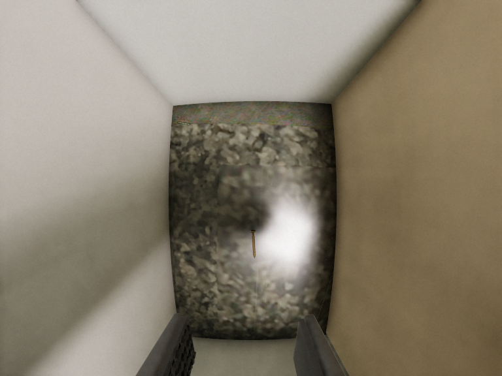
Sighting down the gripper, is pixel (82, 211) within 2 inches of that line? (yes/no)

No

From the TCP, which is closer: pixel (235, 15) or pixel (404, 296)?

pixel (404, 296)

From this vantage point, how far off is pixel (82, 211) in inches?

3.7

